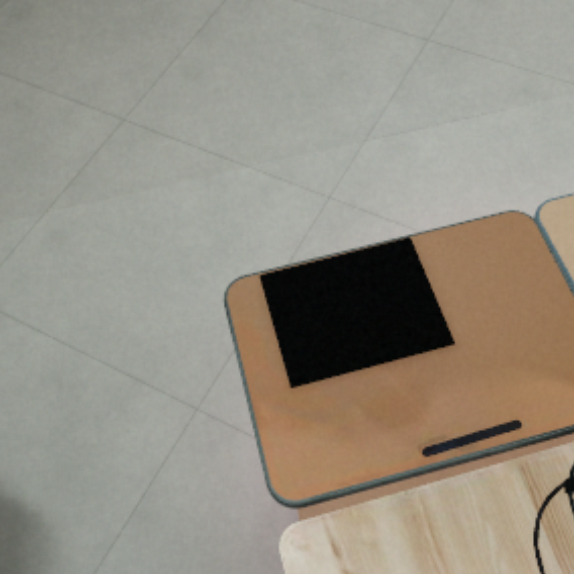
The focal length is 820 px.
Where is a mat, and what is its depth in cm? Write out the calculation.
Position in the image: (401, 320)
Endpoints: (275, 332), (432, 289)
Span in pixels = sqrt((432 - 275)^2 + (332 - 289)^2) = 163 px
Actual span: about 29.8 cm
Distance from the camera = focal length * actual span / span in pixels = 820 * 29.8 / 163 = 149.9 cm
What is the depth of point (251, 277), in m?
1.541
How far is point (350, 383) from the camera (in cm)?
140.8
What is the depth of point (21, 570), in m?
1.995
